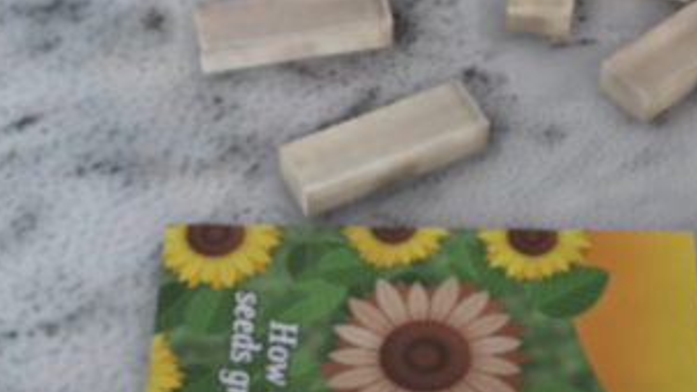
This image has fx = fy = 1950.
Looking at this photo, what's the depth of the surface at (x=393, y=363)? 66.2 centimeters.
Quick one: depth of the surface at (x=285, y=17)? 75.7 centimeters.
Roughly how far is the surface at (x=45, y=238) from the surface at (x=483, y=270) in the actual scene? 16.0 centimeters.
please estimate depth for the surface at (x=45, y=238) 71.1 centimeters.
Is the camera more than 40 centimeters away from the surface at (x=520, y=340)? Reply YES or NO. YES.
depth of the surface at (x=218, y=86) 75.6 centimeters.
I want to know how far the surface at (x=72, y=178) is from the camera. 72.8 centimeters.
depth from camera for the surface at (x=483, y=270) 68.8 centimeters.
